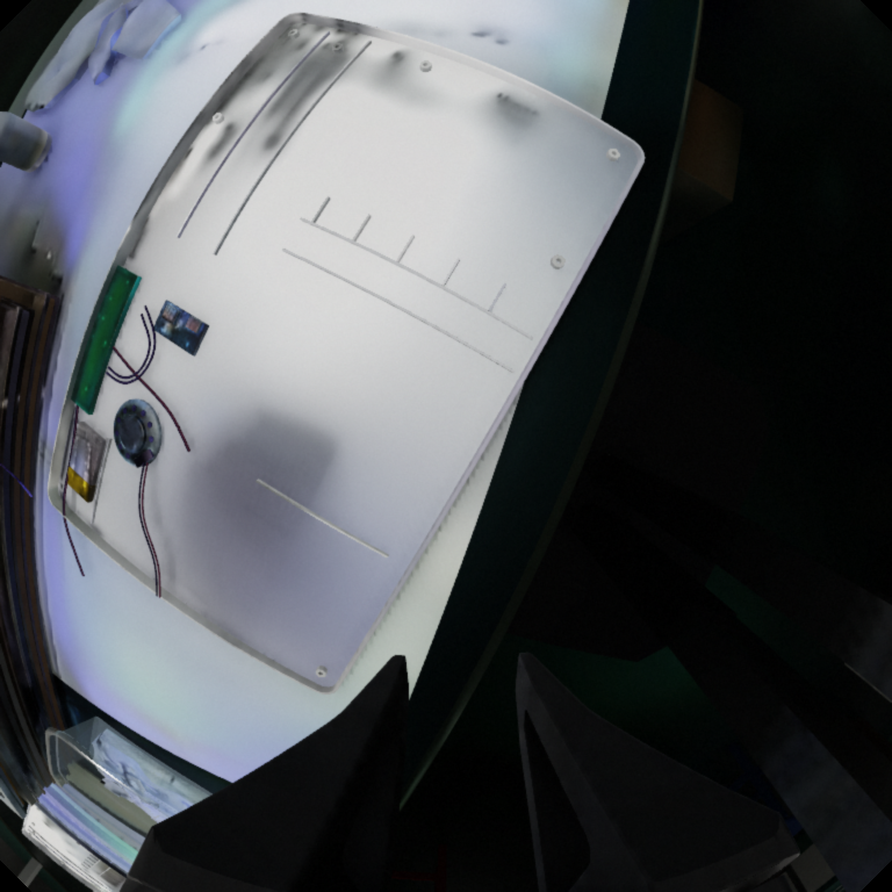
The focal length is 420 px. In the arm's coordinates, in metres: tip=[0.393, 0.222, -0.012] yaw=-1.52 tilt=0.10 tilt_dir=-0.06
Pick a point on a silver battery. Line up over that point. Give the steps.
Silver battery: at (92, 445)
Spot straight below the gripper: (457, 565)
Error right in the picture ≈ -0.169 m
Error up in the picture ≈ 0.054 m
Picture right, in the arm's axes = (cos(yaw), sin(yaw)) = (cos(-1.52), sin(-1.52)) = (0.051, -0.999)
Picture up, in the arm's axes = (-sin(yaw), cos(yaw)) = (0.999, 0.051)
Move = error right * picture right + error up * picture up = -0.169 * (0.051, -0.999) + 0.054 * (0.999, 0.051) = (0.045, 0.172) m
New position = tip + move = (0.393, 0.222) + (0.045, 0.172) = (0.438, 0.394) m
Length of the move = sqrt(0.045^2 + 0.172^2) = 0.178 m
Lined up already (within 0.02 m)? 0.178 >= 0.02, so no
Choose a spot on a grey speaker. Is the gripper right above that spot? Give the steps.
Grey speaker: at (130, 440)
Spot straight below the gripper: (457, 565)
Error right in the picture ≈ -0.141 m
Error up in the picture ≈ 0.055 m
Picture right, in the arm's axes = (cos(yaw), sin(yaw)) = (cos(-1.52), sin(-1.52)) = (0.051, -0.999)
Picture up, in the arm's axes = (-sin(yaw), cos(yaw)) = (0.999, 0.051)
Move = error right * picture right + error up * picture up = -0.141 * (0.051, -0.999) + 0.055 * (0.999, 0.051) = (0.048, 0.144) m
New position = tip + move = (0.393, 0.222) + (0.048, 0.144) = (0.441, 0.366) m
Length of the move = sqrt(0.048^2 + 0.144^2) = 0.152 m
Lined up (within 0.02 m)? 0.152 >= 0.02, so no
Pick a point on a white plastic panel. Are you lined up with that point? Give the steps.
White plastic panel: at (416, 221)
Spot straight below the gripper: (457, 565)
Error right in the picture ≈ -0.012 m
Error up in the picture ≈ 0.134 m
Picture right, in the arm's axes = (cos(yaw), sin(yaw)) = (cos(-1.52), sin(-1.52)) = (0.051, -0.999)
Picture up, in the arm's axes = (-sin(yaw), cos(yaw)) = (0.999, 0.051)
Move = error right * picture right + error up * picture up = -0.012 * (0.051, -0.999) + 0.134 * (0.999, 0.051) = (0.133, 0.019) m
New position = tip + move = (0.393, 0.222) + (0.133, 0.019) = (0.526, 0.241) m
Length of the move = sqrt(0.133^2 + 0.019^2) = 0.134 m
Lined up (within 0.02 m)? 0.134 >= 0.02, so no
